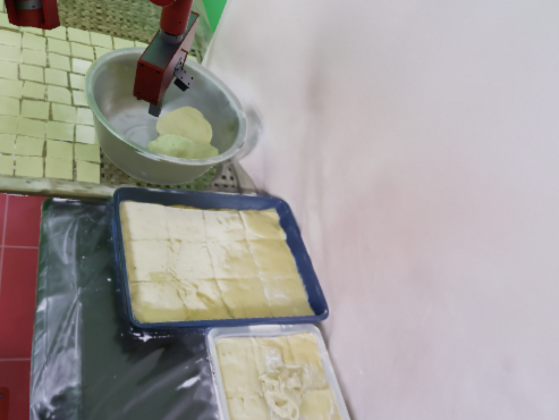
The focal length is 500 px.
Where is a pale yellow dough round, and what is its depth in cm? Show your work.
Pixel: (194, 124)
Edges: (159, 118), (211, 128)
Apparent size = √((211 - 159)² + (128 - 118)²) = 53 px
Actual size ≈ 10.7 cm
Distance from the camera = focal length · actual size / apparent size = 500 · 10.7 / 53 = 100.9 cm
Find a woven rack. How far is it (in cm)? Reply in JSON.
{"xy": [83, 0], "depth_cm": 119.4}
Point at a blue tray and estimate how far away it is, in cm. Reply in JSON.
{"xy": [262, 203], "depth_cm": 94.0}
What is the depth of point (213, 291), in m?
0.799
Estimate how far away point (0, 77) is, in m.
0.933
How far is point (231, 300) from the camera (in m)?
0.800
